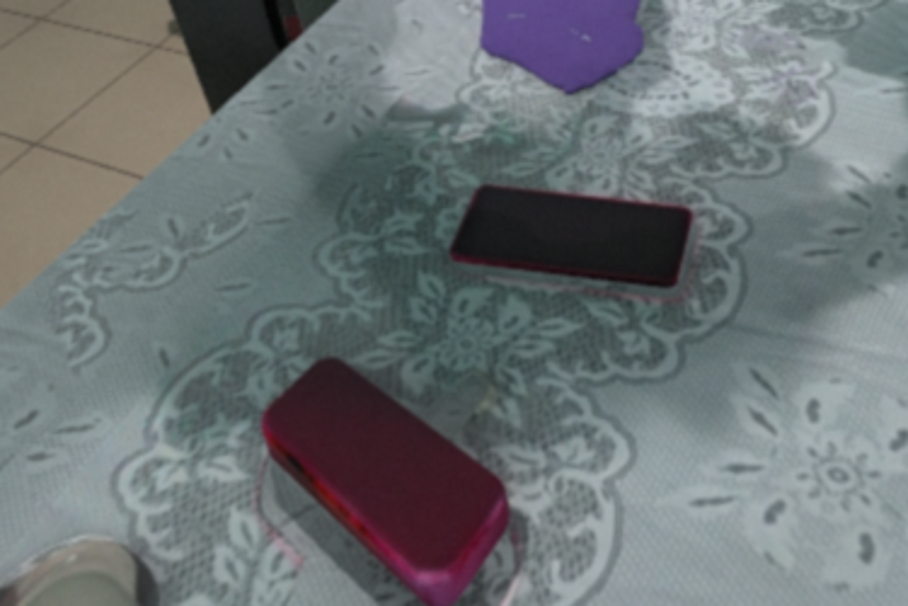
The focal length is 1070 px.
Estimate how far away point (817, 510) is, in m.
0.61
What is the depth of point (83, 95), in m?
2.42
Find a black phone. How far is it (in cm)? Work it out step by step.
Location: (599, 248)
Endpoints: (461, 220), (687, 248)
Span in the image = sqrt((687 - 461)^2 + (248 - 220)^2) = 228 px
Actual span: about 17.1 cm
Depth = focal length * actual span / span in the image = 1070 * 17.1 / 228 = 80.2 cm
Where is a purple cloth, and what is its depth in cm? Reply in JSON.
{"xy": [589, 27], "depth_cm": 100.0}
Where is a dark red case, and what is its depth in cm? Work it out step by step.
Location: (424, 546)
Endpoints: (341, 525), (433, 429)
Span in the image = sqrt((433 - 341)^2 + (525 - 429)^2) = 133 px
Actual span: about 7.5 cm
Depth = focal length * actual span / span in the image = 1070 * 7.5 / 133 = 60.3 cm
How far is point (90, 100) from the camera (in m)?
2.41
